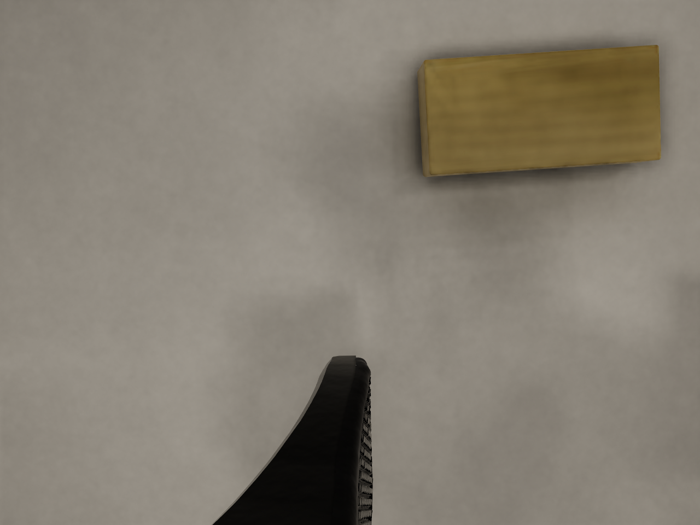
- If I drew a straight line from the wooden block located at [555, 120] to the spot at [683, 426], how long would it be?
1: 15.7 centimeters
2: 9.5 centimeters
- 2
- Between the spot at [648, 281] and the spot at [160, 367], what's the distance?
1: 13.7 centimeters
2: 29.9 centimeters
- 1
- From the camera, how far is the wooden block located at [555, 120]?
1: 76.4 centimeters
2: 34.8 centimeters
3: 167.8 centimeters
4: 15.9 centimeters
- 4
- Depth to the spot at [683, 426], please.
1: 6.7 centimeters
2: 18.2 centimeters
3: 11.0 centimeters
- 2
- Please report the distance between the lens and the spot at [233, 25].
1: 3.8 centimeters
2: 35.5 centimeters
3: 16.9 centimeters
4: 8.0 centimeters
- 3
- From where the camera sits, does the spot at [312, 466] lie nearer than the spot at [160, 367]?
1: No
2: Yes
- 2
- how far away is the spot at [241, 171] from the camera in this shot
1: 92.0 centimeters
2: 52.7 centimeters
3: 30.1 centimeters
4: 17.2 centimeters
- 4
